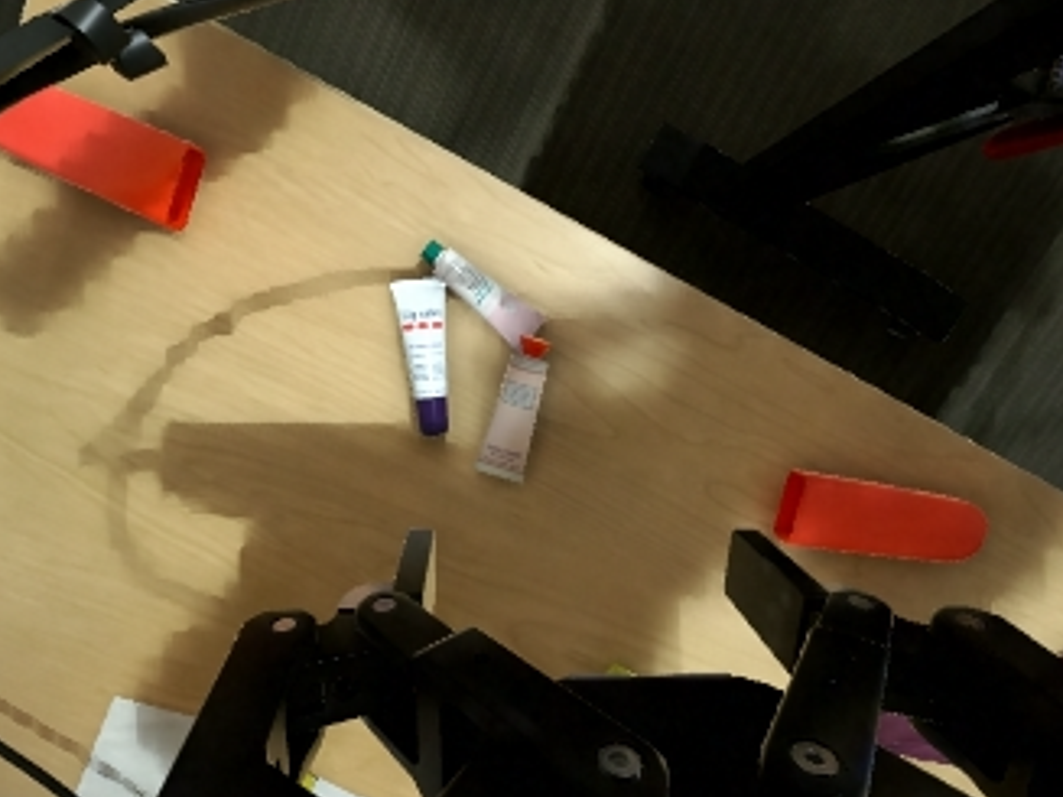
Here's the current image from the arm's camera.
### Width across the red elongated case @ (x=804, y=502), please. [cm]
Looks like 4.1 cm.

